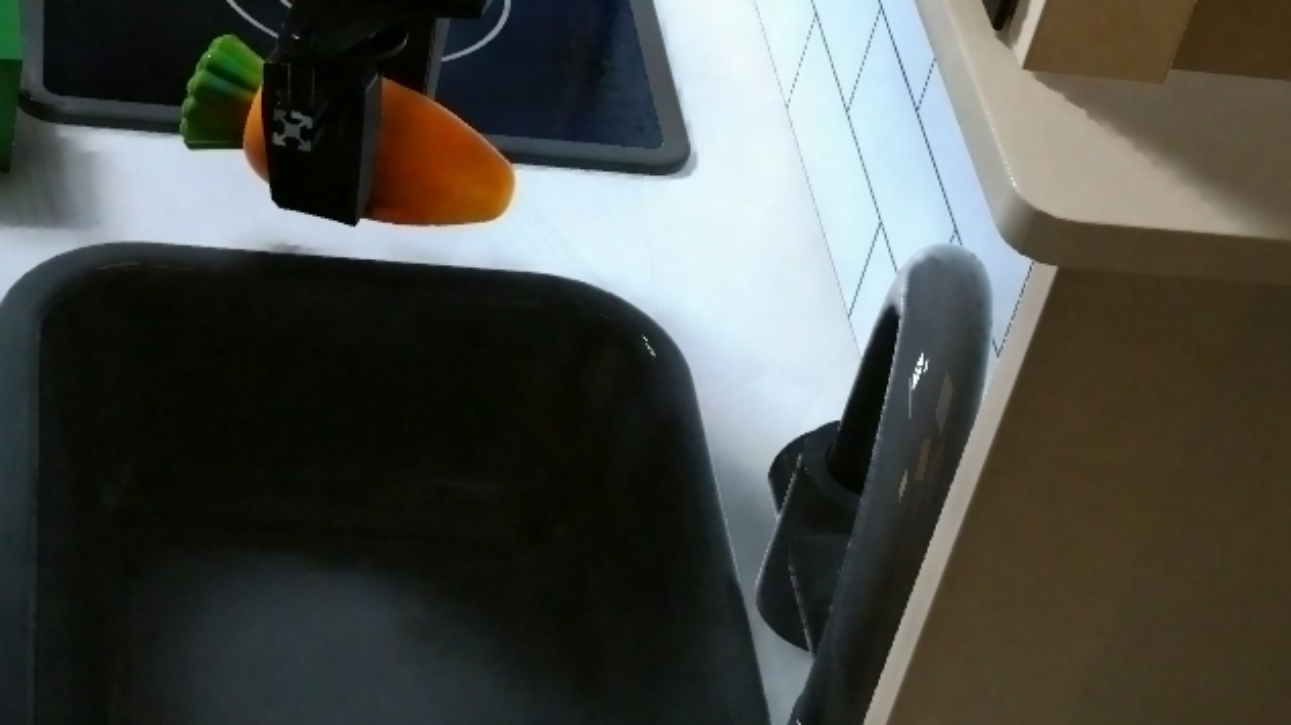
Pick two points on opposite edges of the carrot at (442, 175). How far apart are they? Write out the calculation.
Real span ≈ 3.0 cm
Edges: (435, 226), (452, 112)
Span in pixels = √((452 − 435)² + (226 − 112)²) = 115 px
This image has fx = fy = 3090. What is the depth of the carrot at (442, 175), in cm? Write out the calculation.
Distance = focal length × real span ÷ span in pixels = 3090 × 3.0 ÷ 115 = 80.6 cm
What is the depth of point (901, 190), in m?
0.828
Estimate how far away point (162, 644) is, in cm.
78.9
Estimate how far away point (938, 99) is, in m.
0.805
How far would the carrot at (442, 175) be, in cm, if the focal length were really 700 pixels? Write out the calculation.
Distance = focal length × real span ÷ span in pixels = 700 × 3.0 ÷ 115 = 18.3 cm
